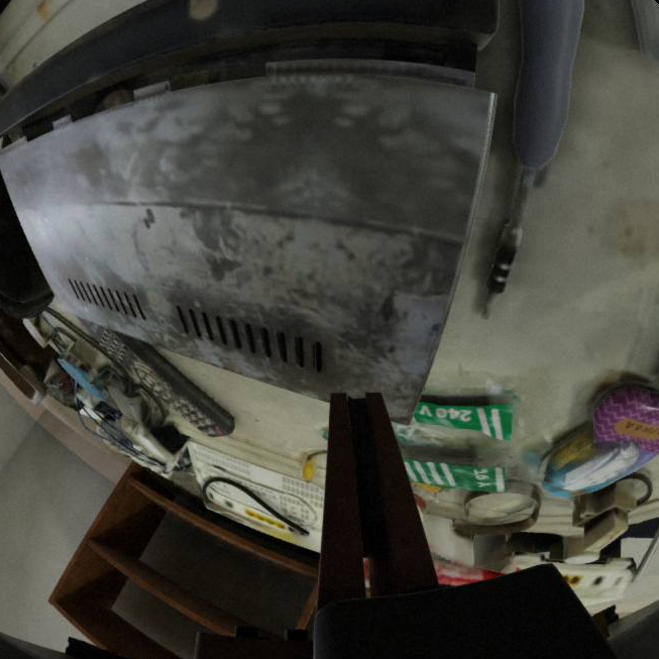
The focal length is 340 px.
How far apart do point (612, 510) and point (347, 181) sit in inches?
10.25

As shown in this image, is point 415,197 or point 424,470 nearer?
point 415,197

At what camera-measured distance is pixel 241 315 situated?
0.410 ft

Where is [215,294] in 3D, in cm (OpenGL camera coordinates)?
(-4.3, 1.4, -12.2)

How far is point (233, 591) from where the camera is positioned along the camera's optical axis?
95.4 centimetres

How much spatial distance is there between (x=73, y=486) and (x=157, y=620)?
77.6cm

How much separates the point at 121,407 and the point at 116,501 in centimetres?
83.1

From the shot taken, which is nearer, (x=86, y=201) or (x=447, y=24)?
(x=447, y=24)

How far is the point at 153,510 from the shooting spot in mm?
1065

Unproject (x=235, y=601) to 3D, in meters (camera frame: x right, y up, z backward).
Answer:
(-0.333, -1.000, -0.925)

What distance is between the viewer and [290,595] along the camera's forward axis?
37.82 inches

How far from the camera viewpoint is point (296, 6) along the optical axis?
1.93 inches

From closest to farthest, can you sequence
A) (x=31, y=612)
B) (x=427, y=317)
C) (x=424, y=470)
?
1. (x=427, y=317)
2. (x=424, y=470)
3. (x=31, y=612)

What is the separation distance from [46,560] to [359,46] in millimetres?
1877

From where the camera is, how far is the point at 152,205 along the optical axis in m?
0.103

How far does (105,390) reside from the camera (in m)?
0.332

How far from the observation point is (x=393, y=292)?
0.313 feet
